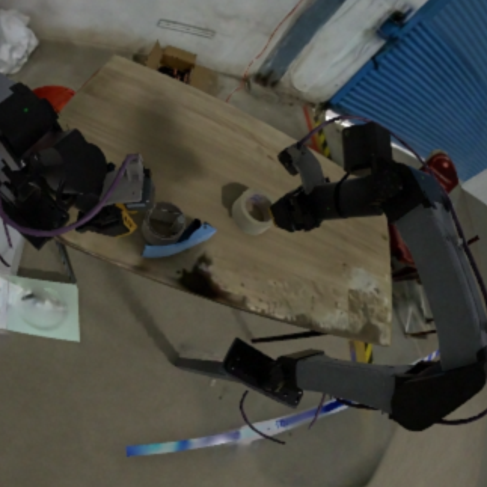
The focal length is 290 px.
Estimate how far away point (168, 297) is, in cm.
127.0
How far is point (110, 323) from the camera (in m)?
1.108
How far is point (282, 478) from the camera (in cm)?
108.4
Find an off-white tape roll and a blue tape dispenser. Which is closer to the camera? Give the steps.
Off-white tape roll: at (240, 211), depth ~ 66.0 cm
Blue tape dispenser: at (199, 234), depth ~ 57.4 cm
Depths: 57.4 < 66.0
Closer to the camera: blue tape dispenser
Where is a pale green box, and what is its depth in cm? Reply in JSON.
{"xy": [58, 299], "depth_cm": 98.2}
